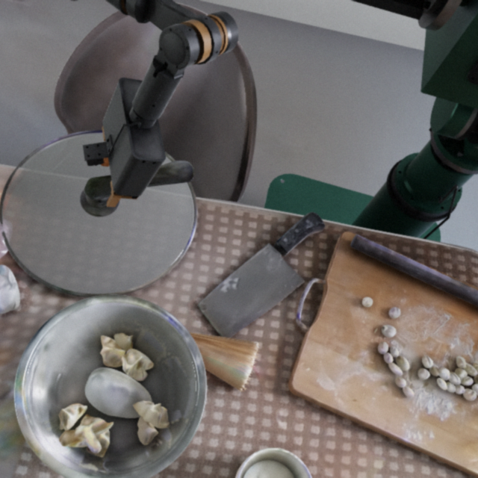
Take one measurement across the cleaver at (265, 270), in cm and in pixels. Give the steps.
True size ~ 8.6 cm
Edges: (253, 256), (286, 296)
Size in pixels = sqrt((286 - 253)**2 + (296 - 256)**2) = 52 px
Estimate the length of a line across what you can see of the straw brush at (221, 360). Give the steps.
True size ~ 6.0 cm
Edges: (219, 377), (225, 336)
Size in pixels = sqrt((225 - 219)**2 + (377 - 336)**2) = 41 px
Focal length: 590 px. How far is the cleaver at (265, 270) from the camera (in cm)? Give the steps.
Depth = focal length * true size / size in pixels = 590 * 8.6 / 52 = 97.6 cm
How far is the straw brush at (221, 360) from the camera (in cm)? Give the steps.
Depth = focal length * true size / size in pixels = 590 * 6.0 / 41 = 86.3 cm
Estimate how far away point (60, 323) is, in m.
0.83
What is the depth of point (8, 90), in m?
1.97
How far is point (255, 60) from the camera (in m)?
2.17
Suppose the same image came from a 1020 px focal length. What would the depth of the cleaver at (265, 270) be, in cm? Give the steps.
Depth = focal length * true size / size in pixels = 1020 * 8.6 / 52 = 168.7 cm
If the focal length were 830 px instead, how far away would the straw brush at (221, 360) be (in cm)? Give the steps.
Depth = focal length * true size / size in pixels = 830 * 6.0 / 41 = 121.5 cm
